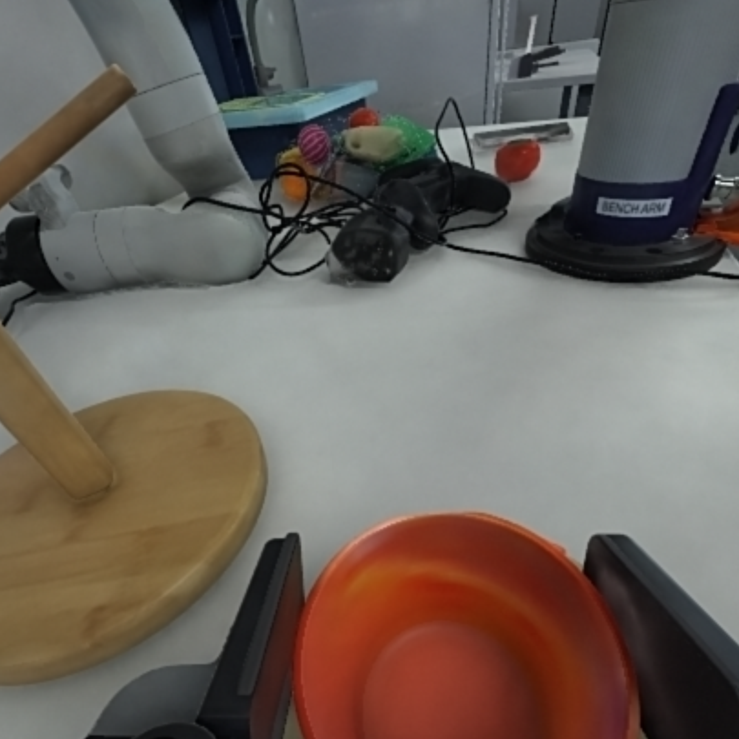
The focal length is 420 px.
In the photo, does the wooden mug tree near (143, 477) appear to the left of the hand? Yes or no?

Yes

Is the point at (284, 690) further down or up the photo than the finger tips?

Down

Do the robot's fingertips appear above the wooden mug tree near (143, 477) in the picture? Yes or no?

No

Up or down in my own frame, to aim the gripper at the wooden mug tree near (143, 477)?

Down

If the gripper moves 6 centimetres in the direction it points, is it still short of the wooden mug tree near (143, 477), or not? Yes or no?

Yes

